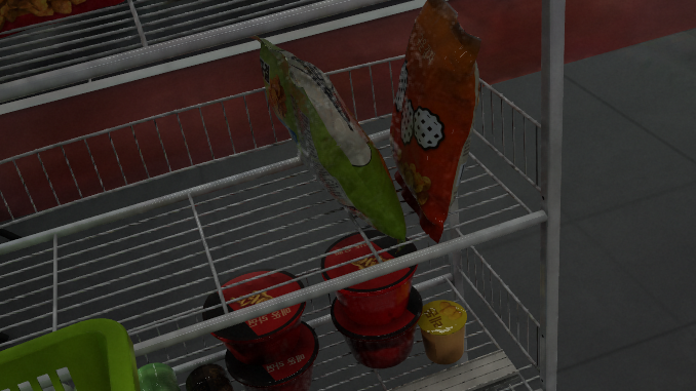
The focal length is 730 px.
Q: What distance separates the yellow-lidded cup at (439,323) from the camera?
A: 92.2 cm.
Q: Does the camera see the orange snack bag at (437,112) from a shorter distance than the flat shelf strip at (450,380)?
A: Yes.
Q: Which of the two, the white wire rack at (552,65) or the noodle bowl at (371,351), is further from the camera?
A: The noodle bowl.
Q: Can you tell how far point (126,253) is from the camera?
A: 189.9 cm.
Q: What depth does the camera see the green basket at (85,345) at?
A: 46.7 cm.
